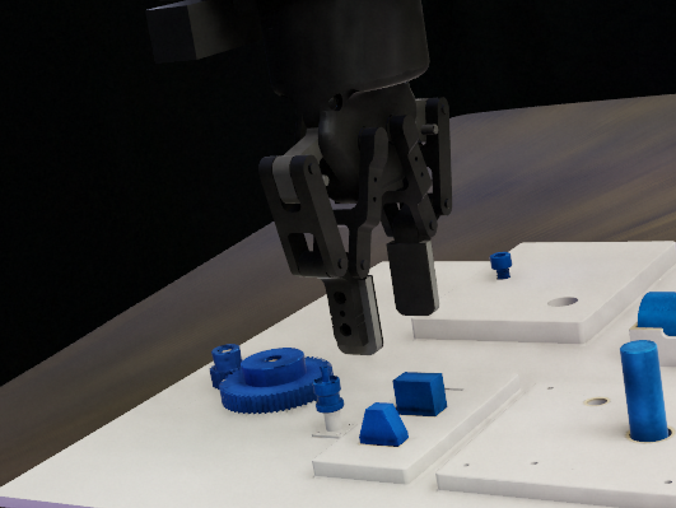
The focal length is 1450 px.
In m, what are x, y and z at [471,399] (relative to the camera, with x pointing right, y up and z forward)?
(0.064, -0.070, 0.697)

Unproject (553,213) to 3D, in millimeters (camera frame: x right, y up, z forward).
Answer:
(163, 31, 1094)

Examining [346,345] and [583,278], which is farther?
[583,278]

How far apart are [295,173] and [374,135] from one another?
51mm

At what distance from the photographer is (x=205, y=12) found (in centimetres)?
66.9

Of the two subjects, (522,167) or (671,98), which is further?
(671,98)

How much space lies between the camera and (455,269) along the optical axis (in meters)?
0.962

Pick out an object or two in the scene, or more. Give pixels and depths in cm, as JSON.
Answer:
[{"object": "small blue peg", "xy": [331, 402], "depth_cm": 70.1}, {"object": "blue short cylinder", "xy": [638, 392], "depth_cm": 60.9}, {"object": "small blue block", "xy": [382, 432], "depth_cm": 65.7}, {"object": "blue small gear", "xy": [219, 371], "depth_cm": 80.0}, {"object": "blue round gear", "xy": [289, 373], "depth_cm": 76.1}]

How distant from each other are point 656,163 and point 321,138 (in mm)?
620

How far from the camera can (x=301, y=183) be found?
627mm

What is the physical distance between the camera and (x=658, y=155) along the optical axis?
1228 mm

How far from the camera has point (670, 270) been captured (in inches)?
34.51

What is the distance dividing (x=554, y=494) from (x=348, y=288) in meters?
0.139

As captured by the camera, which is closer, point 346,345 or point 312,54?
point 312,54

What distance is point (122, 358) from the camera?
2.999 ft

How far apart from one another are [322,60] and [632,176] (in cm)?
58.6

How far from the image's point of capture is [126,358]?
913 millimetres

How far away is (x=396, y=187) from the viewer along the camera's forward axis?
0.692 meters
